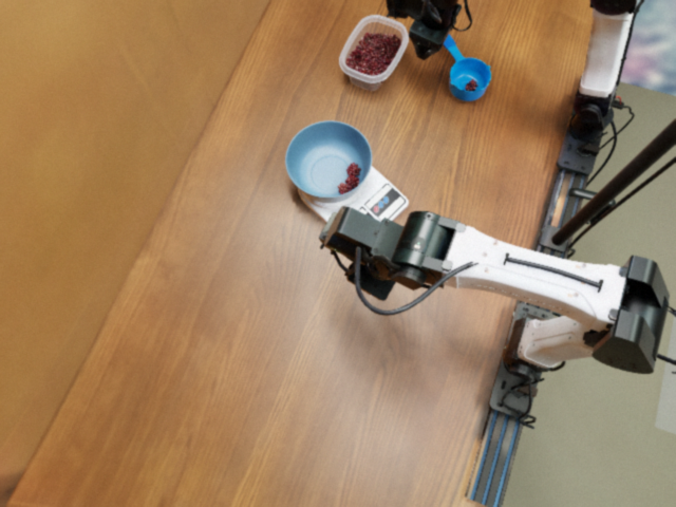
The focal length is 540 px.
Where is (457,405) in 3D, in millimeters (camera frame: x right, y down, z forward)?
(218, 276, 979)

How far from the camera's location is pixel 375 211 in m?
1.086

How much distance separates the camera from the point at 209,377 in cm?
101.5

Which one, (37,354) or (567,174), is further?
(567,174)

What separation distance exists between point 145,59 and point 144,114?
97 millimetres

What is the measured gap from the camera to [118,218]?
995 millimetres

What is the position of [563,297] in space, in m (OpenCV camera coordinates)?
(0.234, 0.046, 0.558)

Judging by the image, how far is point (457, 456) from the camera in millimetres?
951

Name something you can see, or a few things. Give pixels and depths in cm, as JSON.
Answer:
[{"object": "blue scoop", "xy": [473, 71], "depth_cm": 118.9}, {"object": "bowl", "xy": [330, 139], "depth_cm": 110.3}, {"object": "clear plastic container", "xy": [390, 24], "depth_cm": 117.6}]

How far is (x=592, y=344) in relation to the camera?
627 mm

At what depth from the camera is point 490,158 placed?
1.134 metres

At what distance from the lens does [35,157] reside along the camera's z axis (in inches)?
29.55

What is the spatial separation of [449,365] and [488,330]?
0.103 m

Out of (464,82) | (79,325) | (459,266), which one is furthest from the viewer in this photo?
(464,82)

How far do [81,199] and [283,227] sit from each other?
384 millimetres

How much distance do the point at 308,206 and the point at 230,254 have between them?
0.186 meters

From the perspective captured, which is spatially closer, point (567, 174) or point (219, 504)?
point (219, 504)

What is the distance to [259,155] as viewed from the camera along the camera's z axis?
1.161m
